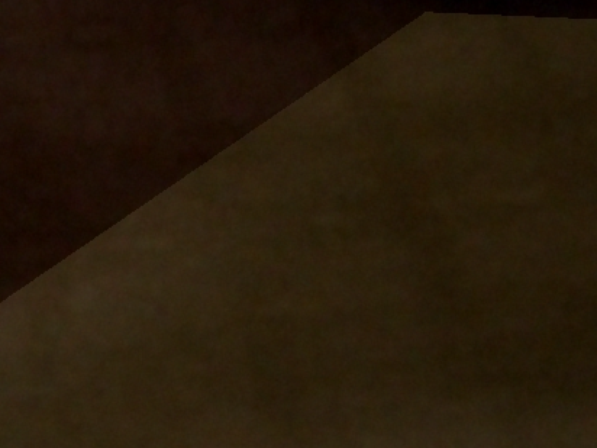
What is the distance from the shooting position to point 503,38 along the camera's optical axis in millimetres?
212

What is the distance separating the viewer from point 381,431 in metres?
0.163

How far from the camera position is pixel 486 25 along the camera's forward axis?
21.4 centimetres

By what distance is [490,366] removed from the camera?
6.67 inches

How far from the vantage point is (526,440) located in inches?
6.38

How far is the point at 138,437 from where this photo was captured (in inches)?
6.35

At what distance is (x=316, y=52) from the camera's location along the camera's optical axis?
209mm

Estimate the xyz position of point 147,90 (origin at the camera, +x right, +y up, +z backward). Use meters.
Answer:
(-0.014, 0.012, -0.201)

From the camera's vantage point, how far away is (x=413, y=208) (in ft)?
0.615

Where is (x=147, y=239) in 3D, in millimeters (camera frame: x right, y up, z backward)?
(-13, -1, -183)

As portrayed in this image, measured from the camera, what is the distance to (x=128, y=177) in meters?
0.190

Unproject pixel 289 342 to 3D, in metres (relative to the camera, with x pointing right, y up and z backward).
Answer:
(-0.001, -0.009, -0.171)
